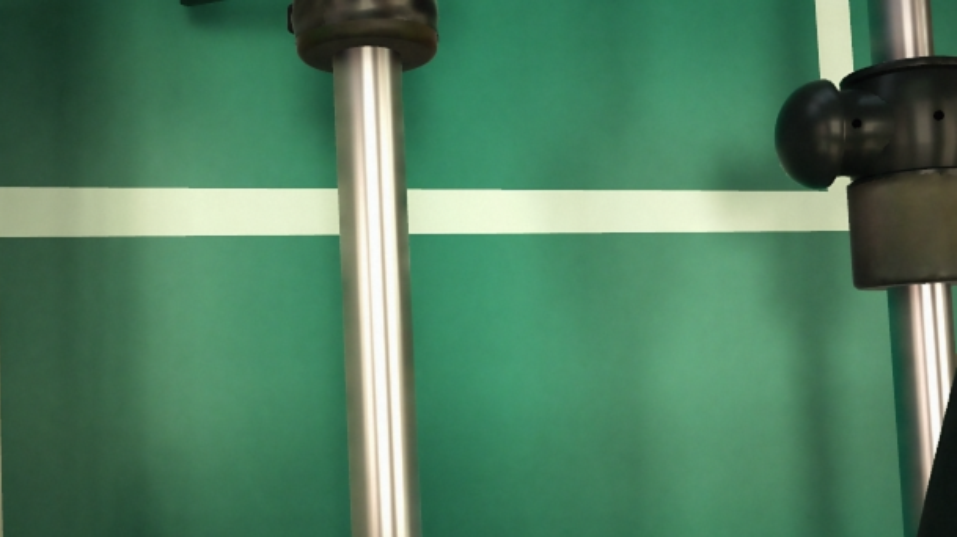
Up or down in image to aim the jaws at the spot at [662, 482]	Down
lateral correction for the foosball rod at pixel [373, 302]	Left by 1.4 centimetres
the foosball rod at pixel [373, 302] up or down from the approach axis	Down
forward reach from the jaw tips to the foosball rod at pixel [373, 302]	13.5 centimetres
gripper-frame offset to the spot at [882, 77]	Right by 11.6 centimetres / down by 2.2 centimetres / forward by 19.9 centimetres
